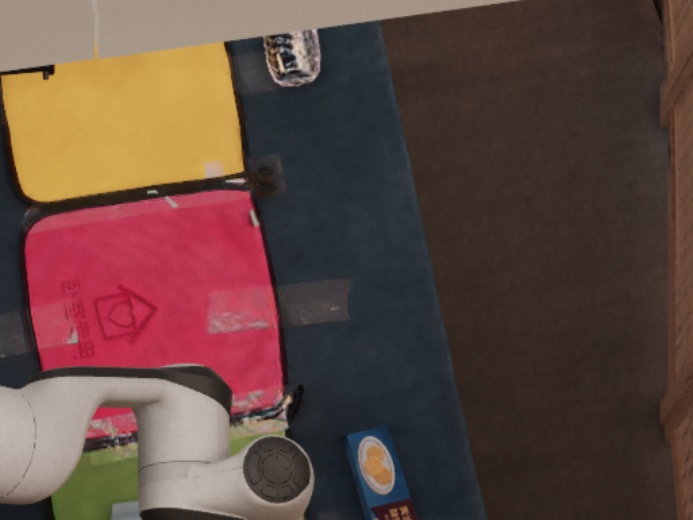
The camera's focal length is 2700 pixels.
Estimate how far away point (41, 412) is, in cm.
259.9
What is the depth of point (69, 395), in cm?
264.9
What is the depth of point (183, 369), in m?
2.79
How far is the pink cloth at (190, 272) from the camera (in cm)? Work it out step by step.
Real size ≈ 41.0 cm
Opposite edges: (28, 225), (349, 318)
Size in the image = √((349 - 28)² + (318 - 225)²) = 334 px
Distance = focal length × real size / size in the image = 2700 × 41.0 / 334 = 331.4 cm
